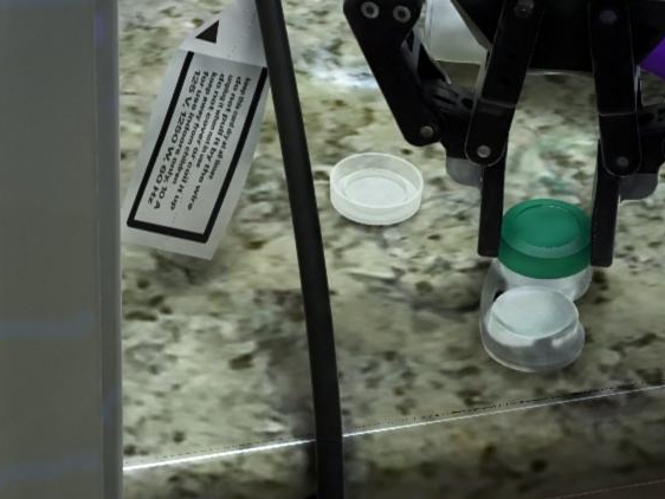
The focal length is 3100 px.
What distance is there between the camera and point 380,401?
0.961 m

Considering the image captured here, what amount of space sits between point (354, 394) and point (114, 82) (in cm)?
21.2

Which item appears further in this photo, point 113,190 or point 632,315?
point 632,315

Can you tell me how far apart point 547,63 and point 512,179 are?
0.111 meters

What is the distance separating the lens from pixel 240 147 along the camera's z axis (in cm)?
100.0

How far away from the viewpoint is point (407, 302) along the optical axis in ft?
3.286

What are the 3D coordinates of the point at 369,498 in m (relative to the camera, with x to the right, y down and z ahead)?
(0.011, 0.077, 0.955)

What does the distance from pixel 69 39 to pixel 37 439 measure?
124 millimetres

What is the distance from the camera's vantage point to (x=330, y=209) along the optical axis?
1.040 m

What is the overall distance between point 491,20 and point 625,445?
14.1 cm

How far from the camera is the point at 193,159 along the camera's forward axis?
99.0cm

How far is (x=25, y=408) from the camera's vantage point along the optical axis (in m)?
0.811

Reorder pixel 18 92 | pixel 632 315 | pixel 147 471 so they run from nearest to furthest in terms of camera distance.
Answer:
pixel 18 92 < pixel 147 471 < pixel 632 315

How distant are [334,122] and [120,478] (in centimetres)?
25.5

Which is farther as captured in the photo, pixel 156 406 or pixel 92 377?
pixel 156 406

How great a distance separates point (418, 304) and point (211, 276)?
0.224ft

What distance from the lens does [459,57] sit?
1.097 m

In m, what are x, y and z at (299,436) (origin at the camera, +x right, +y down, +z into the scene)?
(-0.010, 0.057, 0.946)

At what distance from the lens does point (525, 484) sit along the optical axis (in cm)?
97.0

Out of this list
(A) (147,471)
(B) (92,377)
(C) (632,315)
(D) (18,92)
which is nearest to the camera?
(D) (18,92)

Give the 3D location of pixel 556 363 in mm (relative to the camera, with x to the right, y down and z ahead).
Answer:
(70, 36, 973)

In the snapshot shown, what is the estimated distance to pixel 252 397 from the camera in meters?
0.960

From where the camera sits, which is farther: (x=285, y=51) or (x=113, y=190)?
(x=285, y=51)
